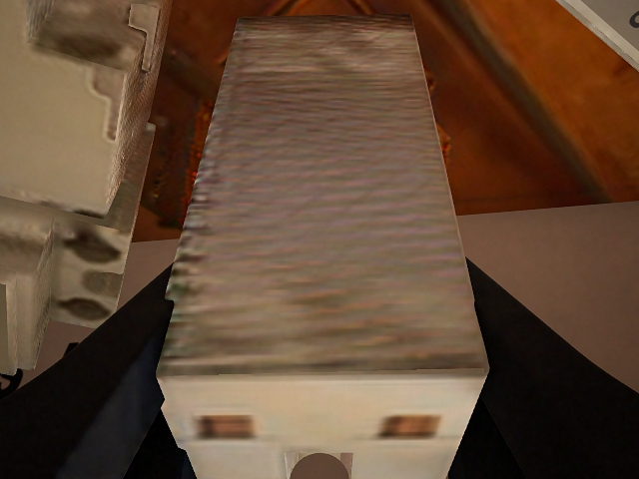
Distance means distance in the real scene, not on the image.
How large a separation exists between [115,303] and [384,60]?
0.249 ft

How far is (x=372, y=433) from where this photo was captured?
0.073m

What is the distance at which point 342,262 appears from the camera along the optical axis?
7.3cm

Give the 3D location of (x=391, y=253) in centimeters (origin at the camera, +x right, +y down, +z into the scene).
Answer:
(0.9, 0.2, 7.4)

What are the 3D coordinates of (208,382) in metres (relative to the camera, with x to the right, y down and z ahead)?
(-0.012, 0.015, 0.064)

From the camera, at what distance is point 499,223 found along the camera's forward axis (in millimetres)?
154

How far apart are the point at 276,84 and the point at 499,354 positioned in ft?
0.197

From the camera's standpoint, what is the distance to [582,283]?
0.452 feet

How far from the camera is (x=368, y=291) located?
0.230ft

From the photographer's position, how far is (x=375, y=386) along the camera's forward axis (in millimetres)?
65

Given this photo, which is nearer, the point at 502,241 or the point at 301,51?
the point at 301,51

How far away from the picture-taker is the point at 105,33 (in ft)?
0.304

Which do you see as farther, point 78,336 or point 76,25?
point 78,336

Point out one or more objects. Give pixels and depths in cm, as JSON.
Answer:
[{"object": "circuit breaker", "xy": [301, 144], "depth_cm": 8.9}]

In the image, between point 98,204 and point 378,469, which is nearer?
point 378,469

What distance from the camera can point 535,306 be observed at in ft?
0.443

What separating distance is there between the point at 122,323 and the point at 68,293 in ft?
0.236

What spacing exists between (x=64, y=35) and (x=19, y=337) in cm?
6.1
